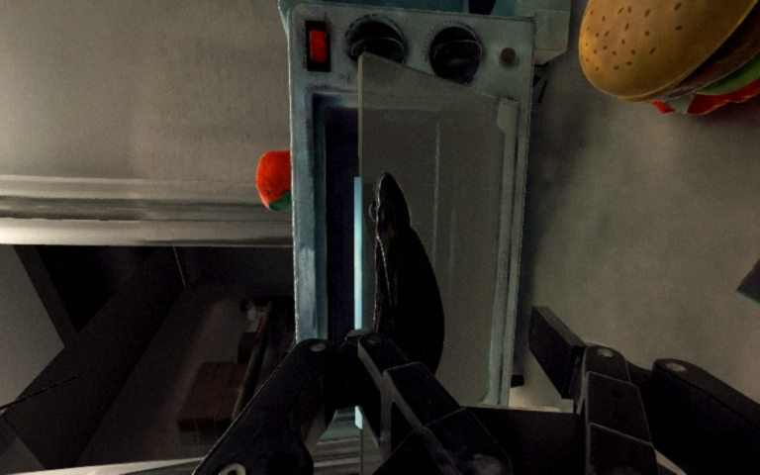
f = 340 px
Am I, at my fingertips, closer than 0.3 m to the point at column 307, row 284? Yes
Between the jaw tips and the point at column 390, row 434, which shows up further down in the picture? The point at column 390, row 434
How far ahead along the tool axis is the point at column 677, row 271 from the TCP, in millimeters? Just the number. 18
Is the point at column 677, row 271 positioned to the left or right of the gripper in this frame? right
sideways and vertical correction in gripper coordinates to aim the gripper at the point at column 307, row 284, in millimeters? 96 to the left; 14 down
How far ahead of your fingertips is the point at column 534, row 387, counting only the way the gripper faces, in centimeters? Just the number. 11.4
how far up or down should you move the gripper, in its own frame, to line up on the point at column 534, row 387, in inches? 4.8 down
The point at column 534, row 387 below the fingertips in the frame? Yes
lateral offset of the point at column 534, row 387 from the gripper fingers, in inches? 3.6 to the right
